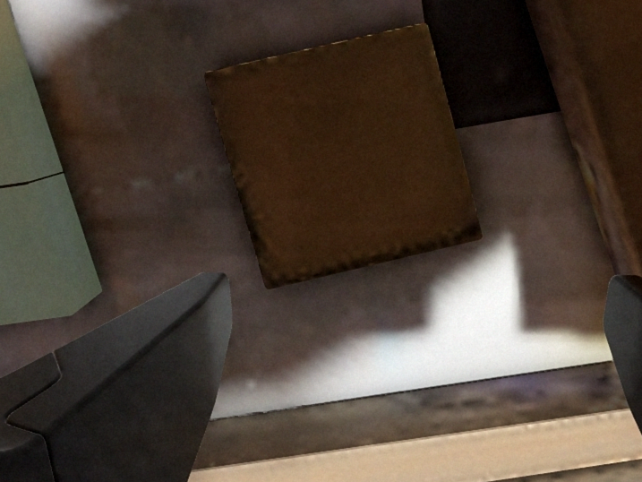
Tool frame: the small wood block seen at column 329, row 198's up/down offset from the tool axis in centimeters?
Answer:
Up by 1.0 cm
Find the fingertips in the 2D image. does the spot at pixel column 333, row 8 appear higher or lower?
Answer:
Higher
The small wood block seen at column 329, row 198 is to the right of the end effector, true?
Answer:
Nope
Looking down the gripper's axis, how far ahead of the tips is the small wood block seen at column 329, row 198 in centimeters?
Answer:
About 2.5 cm
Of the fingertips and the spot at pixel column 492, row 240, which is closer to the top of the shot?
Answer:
The spot at pixel column 492, row 240
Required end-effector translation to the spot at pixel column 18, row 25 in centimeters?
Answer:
Left by 8.1 cm, up by 4.1 cm, forward by 4.0 cm
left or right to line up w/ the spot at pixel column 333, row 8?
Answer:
Left
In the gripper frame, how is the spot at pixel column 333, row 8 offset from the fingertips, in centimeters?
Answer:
Left by 1.6 cm, up by 4.4 cm, forward by 4.3 cm
